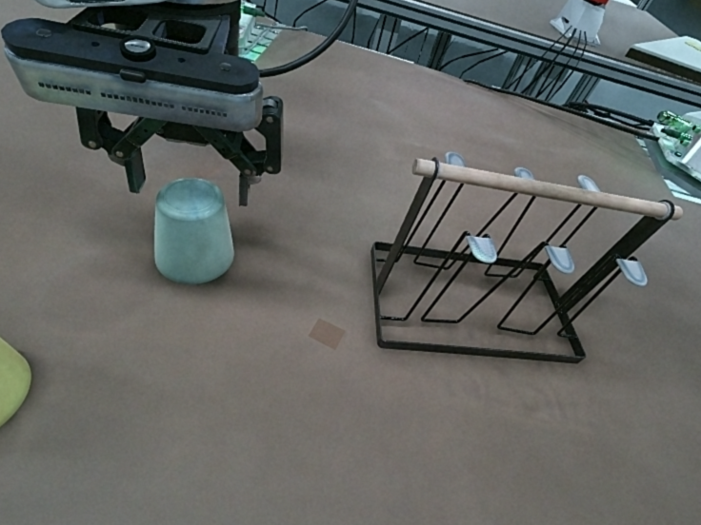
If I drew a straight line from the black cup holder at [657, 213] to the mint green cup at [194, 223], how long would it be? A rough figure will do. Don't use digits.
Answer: forty-one centimetres
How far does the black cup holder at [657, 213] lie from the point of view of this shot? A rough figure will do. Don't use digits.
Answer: thirty-five centimetres
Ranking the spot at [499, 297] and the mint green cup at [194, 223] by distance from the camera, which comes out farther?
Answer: the spot at [499, 297]
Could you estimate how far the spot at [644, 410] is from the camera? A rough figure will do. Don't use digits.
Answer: forty-two centimetres
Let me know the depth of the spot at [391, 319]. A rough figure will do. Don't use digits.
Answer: forty-two centimetres
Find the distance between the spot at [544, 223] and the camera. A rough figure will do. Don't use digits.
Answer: fifty-nine centimetres
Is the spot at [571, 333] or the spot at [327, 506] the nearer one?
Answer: the spot at [327, 506]
